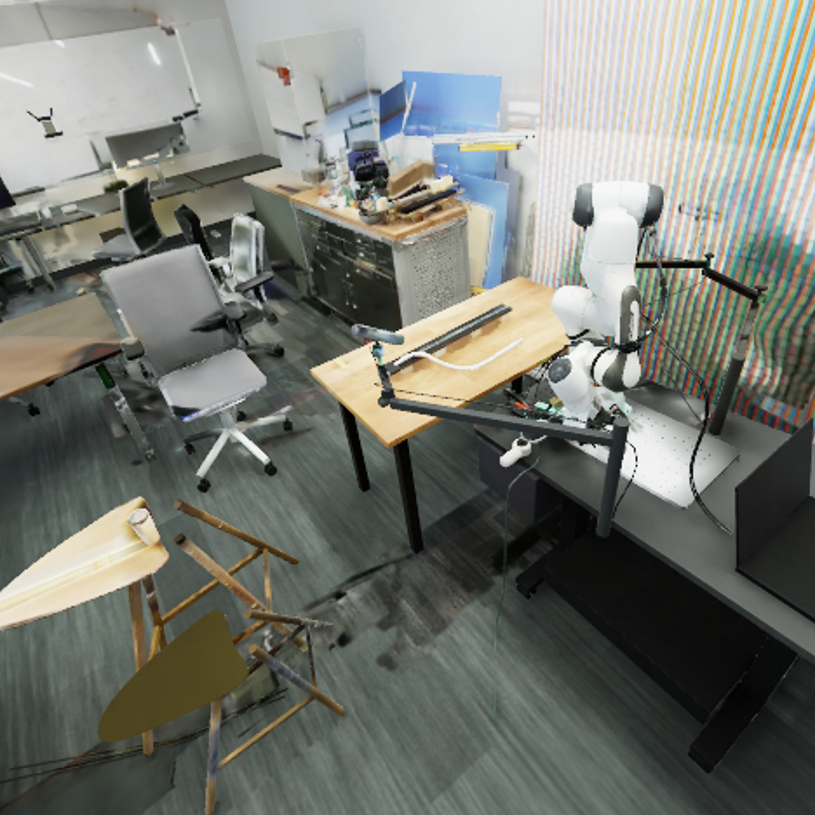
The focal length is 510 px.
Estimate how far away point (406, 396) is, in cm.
190.4
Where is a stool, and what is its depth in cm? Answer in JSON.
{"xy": [157, 687], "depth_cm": 139.7}
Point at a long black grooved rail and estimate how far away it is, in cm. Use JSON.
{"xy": [486, 317], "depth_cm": 218.4}
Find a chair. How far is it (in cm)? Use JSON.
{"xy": [215, 394], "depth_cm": 244.9}
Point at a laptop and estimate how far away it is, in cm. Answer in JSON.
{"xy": [814, 573], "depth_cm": 115.1}
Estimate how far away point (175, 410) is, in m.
2.382
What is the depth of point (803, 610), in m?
1.091
